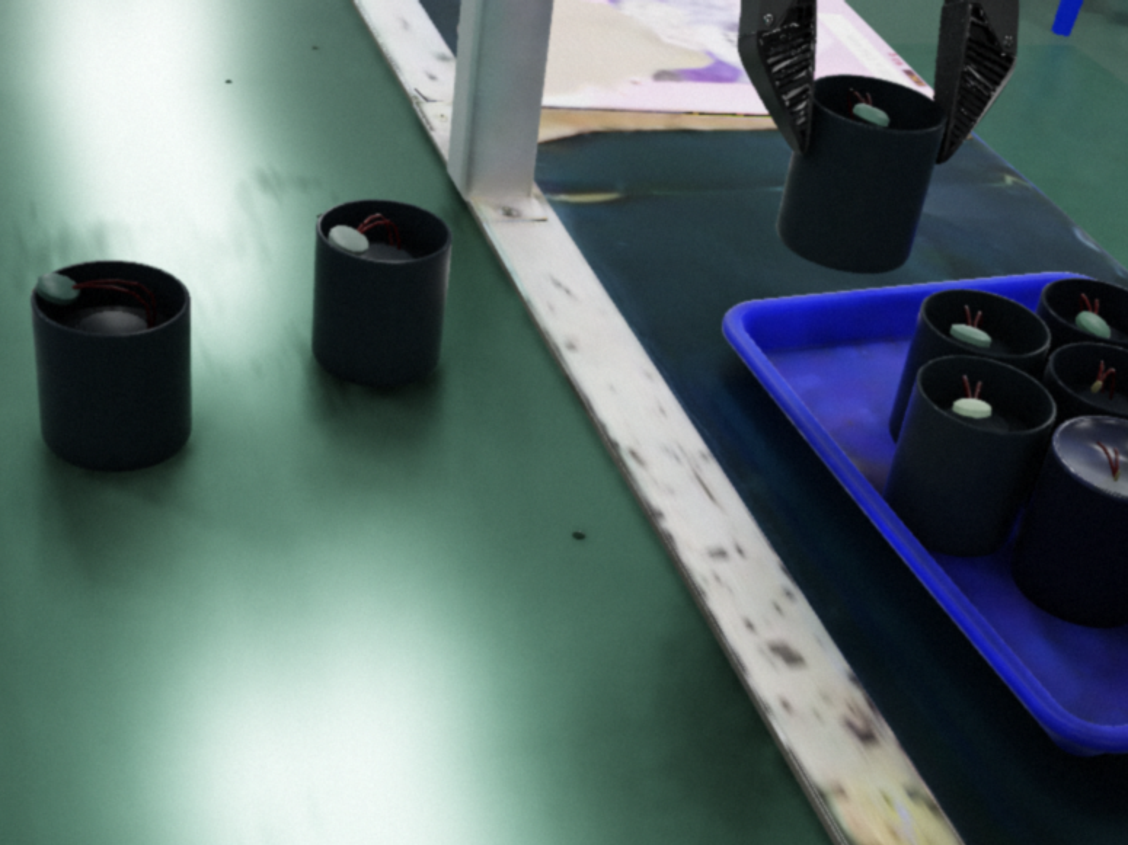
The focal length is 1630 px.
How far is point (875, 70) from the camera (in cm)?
121.2
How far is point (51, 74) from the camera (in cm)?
99.7
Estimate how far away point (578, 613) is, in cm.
66.8
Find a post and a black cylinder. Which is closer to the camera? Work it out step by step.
Post: at (505, 140), depth ≈ 92.8 cm
Black cylinder: at (885, 182), depth ≈ 69.8 cm
Compare the depths: 69.8 < 92.8
Answer: black cylinder
